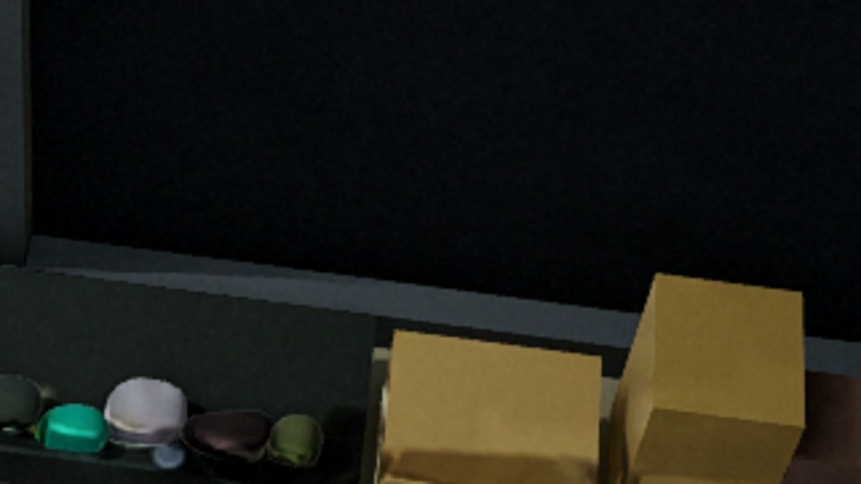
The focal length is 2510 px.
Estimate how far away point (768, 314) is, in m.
1.413
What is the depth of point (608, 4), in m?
1.322
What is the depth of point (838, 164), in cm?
140.9
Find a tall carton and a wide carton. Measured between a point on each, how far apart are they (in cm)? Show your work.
Tall carton: at (736, 415), depth ≈ 137.0 cm
Wide carton: at (501, 471), depth ≈ 142.1 cm
Gap in the image plane ≈ 13.1 cm
Depth gap = 142.1 - 137.0 = 5.1 cm
Total distance = sqrt(gap in the image plane^2 + depth gap^2) = sqrt(13.1^2 + 5.1^2) = 14.1 cm
